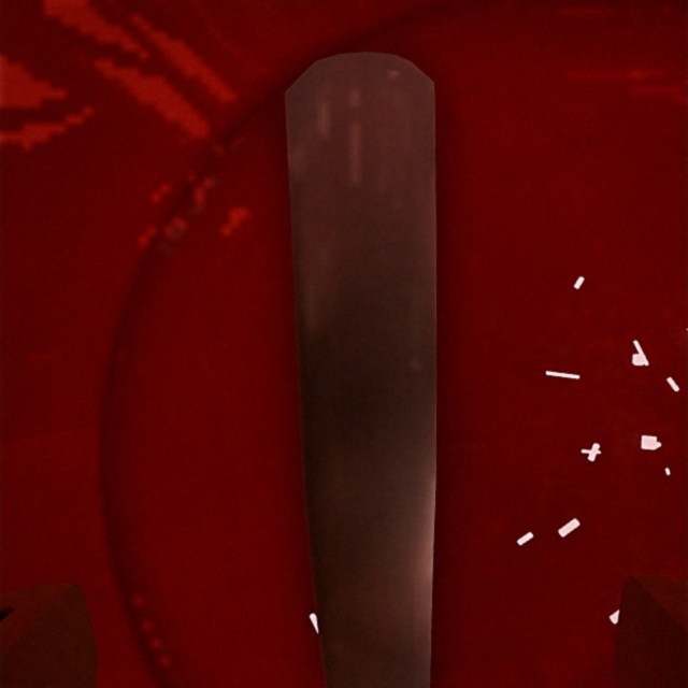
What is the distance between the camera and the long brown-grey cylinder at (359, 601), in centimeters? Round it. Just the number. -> 15
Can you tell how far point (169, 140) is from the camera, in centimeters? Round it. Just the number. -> 16
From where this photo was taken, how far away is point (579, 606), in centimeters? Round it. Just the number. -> 17
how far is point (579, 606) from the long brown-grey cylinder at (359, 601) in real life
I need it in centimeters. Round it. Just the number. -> 5
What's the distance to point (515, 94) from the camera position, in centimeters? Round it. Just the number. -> 17
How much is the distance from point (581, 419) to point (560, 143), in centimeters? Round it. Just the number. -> 6
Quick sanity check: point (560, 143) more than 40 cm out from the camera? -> No
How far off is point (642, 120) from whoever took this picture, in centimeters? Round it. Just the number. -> 16
